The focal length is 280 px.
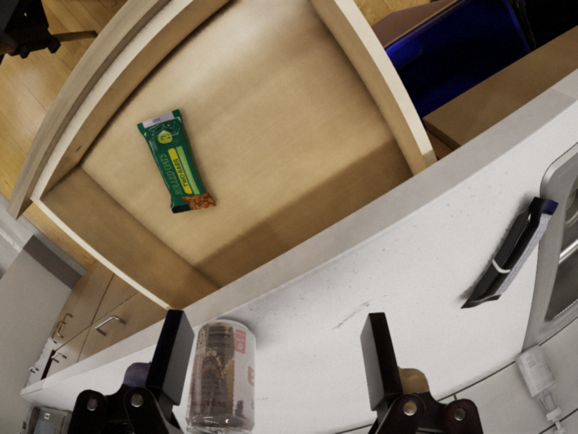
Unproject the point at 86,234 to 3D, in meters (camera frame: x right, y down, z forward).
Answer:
(-0.239, 0.020, 0.275)

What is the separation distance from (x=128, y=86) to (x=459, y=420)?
33.3cm

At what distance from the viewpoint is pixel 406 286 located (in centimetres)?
23.7

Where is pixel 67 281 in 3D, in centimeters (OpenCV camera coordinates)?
(-132.0, 38.5, 130.6)

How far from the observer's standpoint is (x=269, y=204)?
36.2cm

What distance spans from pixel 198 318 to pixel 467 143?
295 millimetres

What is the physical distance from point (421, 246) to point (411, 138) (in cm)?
9.8

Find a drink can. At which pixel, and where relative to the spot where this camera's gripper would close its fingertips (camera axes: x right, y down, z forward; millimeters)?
[212,409], offset (-51, 102, 48)

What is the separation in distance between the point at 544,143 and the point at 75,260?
191.7 cm

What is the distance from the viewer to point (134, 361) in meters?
0.314

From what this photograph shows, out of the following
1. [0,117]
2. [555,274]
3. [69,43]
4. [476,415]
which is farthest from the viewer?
[0,117]

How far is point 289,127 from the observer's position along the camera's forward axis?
304 mm

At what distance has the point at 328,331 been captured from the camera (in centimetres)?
27.2

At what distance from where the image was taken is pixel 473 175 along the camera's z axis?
0.173m

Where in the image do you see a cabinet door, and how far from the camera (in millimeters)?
(87, 311), 715 millimeters

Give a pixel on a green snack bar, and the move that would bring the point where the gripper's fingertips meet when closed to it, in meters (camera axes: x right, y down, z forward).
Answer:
(180, 184), offset (-0.120, -0.079, 0.188)

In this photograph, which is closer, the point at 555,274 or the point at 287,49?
the point at 287,49

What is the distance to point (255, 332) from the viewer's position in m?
0.266

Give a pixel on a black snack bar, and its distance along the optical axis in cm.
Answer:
(526, 236), 18.6 cm

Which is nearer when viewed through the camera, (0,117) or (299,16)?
(299,16)

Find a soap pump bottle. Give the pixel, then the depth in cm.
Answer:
[546,388], 33.8 cm

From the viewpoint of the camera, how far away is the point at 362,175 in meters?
0.344
